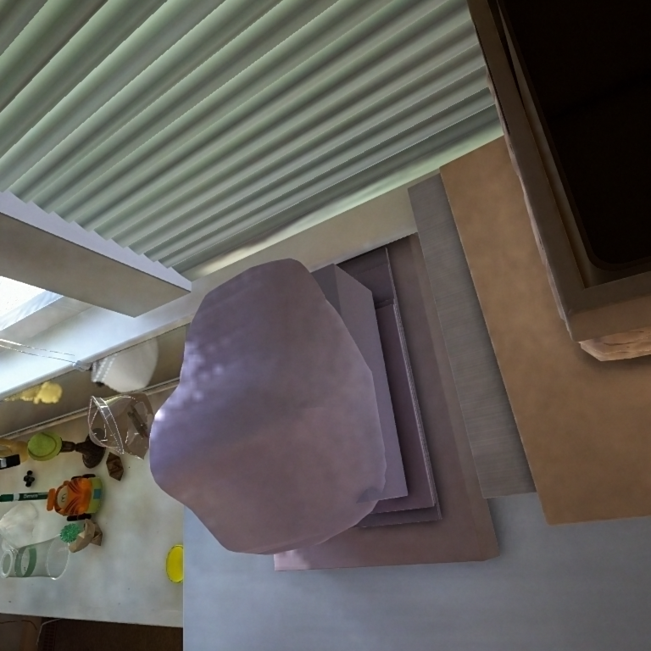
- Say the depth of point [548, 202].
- 6.2 inches
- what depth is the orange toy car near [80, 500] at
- 37.4 inches
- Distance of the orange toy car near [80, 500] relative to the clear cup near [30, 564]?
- 6.6 inches
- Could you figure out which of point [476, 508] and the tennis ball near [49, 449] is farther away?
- the tennis ball near [49, 449]
